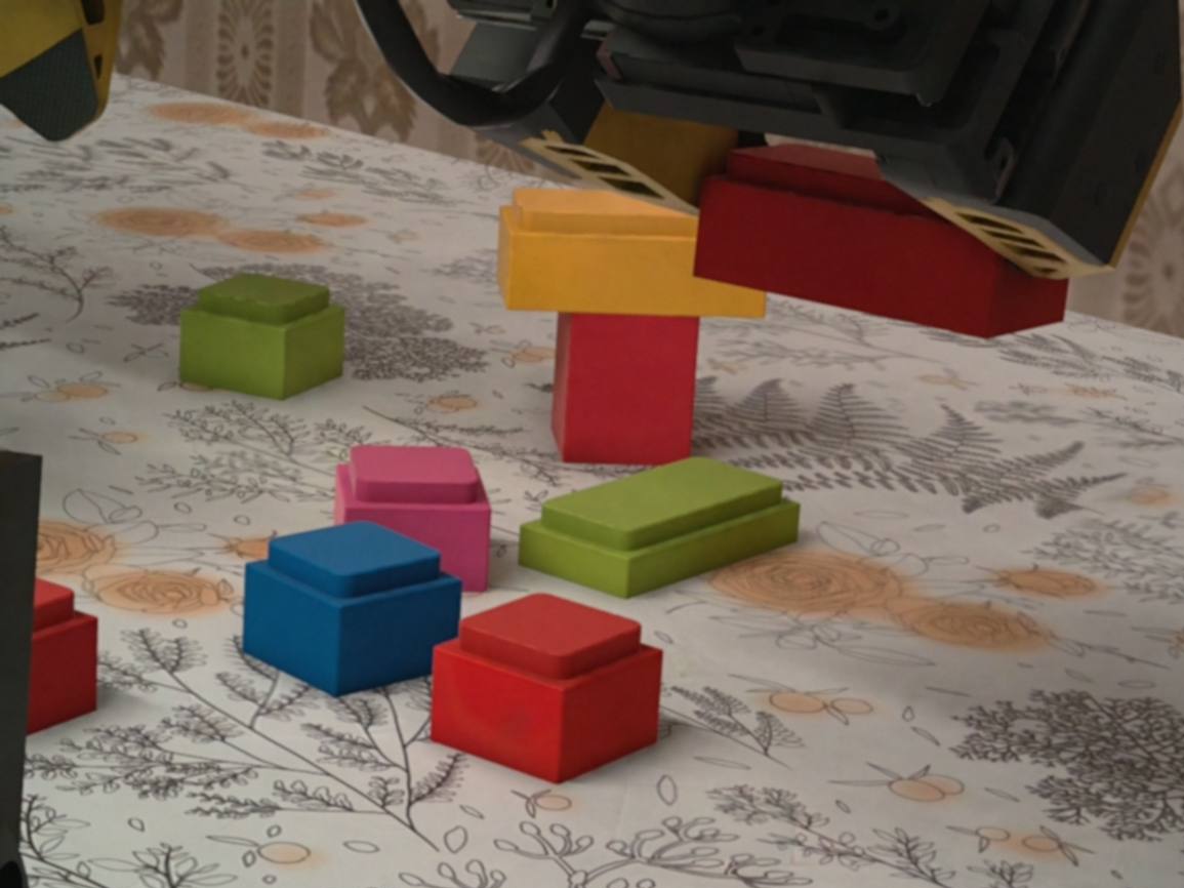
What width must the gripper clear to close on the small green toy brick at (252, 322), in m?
Approximately 0.044 meters.

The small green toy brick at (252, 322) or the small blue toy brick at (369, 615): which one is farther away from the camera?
The small green toy brick.

